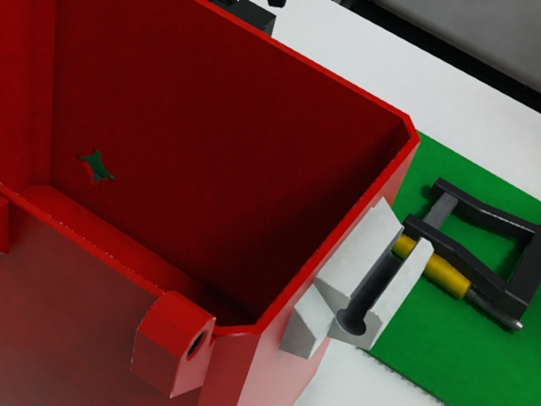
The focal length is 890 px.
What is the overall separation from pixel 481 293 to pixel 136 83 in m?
0.188

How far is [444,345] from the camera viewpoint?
15.72 inches

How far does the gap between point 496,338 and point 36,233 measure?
0.817 ft

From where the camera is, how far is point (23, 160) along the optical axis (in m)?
0.394

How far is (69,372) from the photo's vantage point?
0.265 meters

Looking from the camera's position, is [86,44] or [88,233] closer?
[86,44]

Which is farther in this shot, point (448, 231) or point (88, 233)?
point (448, 231)

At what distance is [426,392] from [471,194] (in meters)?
0.130

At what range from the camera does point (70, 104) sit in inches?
14.61

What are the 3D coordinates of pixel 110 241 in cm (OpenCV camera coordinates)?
(-7.2, 1.7, 39.9)

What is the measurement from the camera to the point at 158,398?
0.244 meters

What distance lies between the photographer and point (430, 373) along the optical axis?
38.7 centimetres

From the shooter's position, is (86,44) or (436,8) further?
(436,8)

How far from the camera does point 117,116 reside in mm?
359

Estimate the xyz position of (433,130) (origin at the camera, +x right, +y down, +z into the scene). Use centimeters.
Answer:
(9.4, -4.2, 50.7)

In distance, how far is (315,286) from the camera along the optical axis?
242mm

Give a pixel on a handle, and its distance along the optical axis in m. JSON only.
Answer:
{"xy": [538, 242], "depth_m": 0.436}

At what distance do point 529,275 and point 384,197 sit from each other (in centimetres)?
16.7
